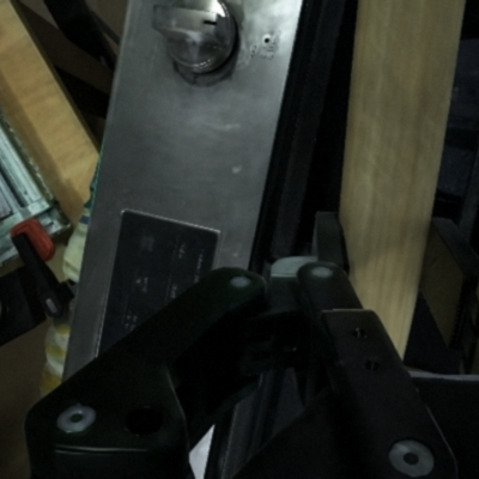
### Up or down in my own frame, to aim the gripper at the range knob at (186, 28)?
Up.

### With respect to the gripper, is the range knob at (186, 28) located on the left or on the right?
Left.

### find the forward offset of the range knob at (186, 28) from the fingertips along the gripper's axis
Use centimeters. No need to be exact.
Roughly 23 cm.

